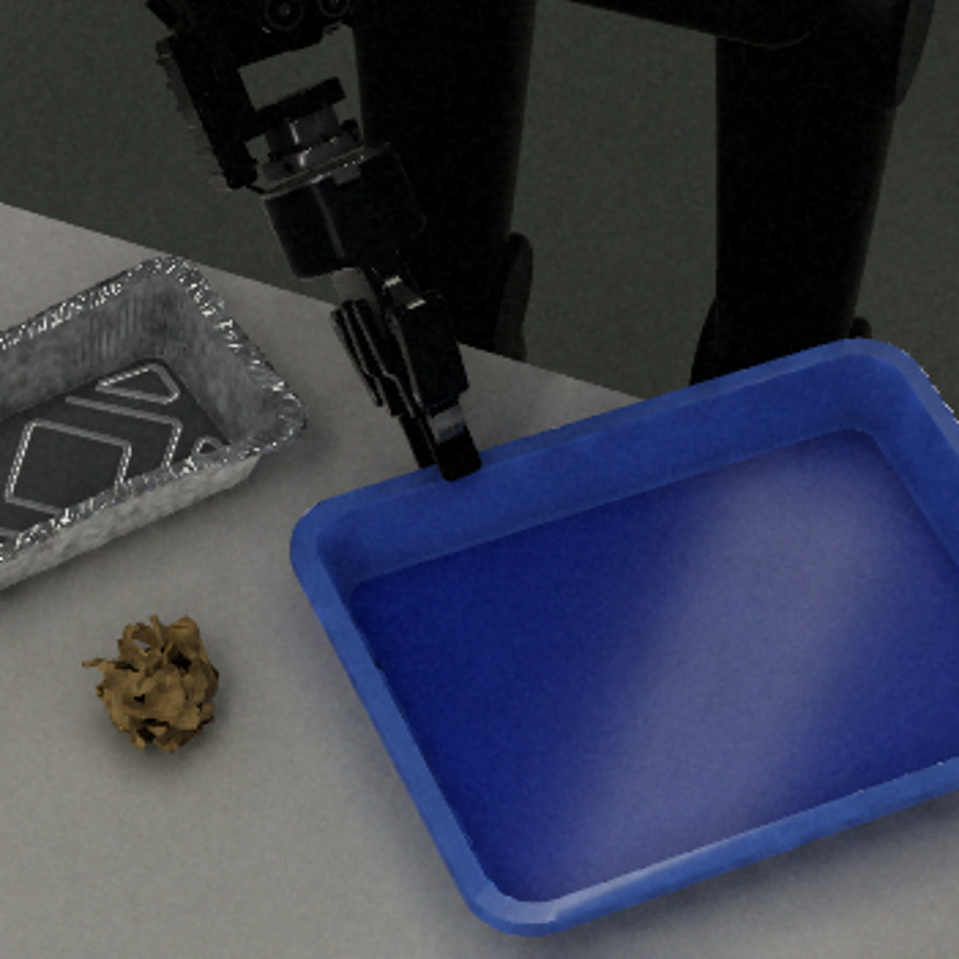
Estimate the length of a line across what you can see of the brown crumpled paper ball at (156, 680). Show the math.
Real size ≈ 6.9 cm
Opposite edges: (128, 623), (188, 743)
Size in pixels = √((188 − 128)² + (743 − 623)²) = 134 px
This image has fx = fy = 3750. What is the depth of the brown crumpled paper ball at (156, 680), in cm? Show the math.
Depth = focal length × real size ÷ size in pixels = 3750 × 6.9 ÷ 134 = 193.1 cm
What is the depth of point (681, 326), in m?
3.16
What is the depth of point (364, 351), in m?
1.97
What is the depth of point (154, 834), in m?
1.86
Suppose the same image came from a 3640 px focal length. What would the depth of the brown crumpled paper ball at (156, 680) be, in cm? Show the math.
Depth = focal length × real size ÷ size in pixels = 3640 × 6.9 ÷ 134 = 187.4 cm
